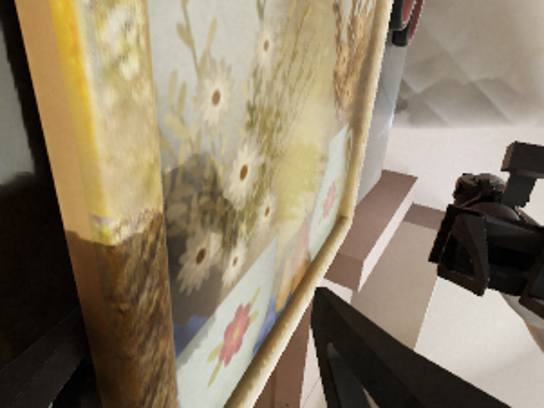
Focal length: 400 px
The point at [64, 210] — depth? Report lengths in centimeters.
7.2
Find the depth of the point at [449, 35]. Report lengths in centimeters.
49.1
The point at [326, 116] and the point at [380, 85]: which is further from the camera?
point at [380, 85]
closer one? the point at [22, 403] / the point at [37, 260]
point at [22, 403]
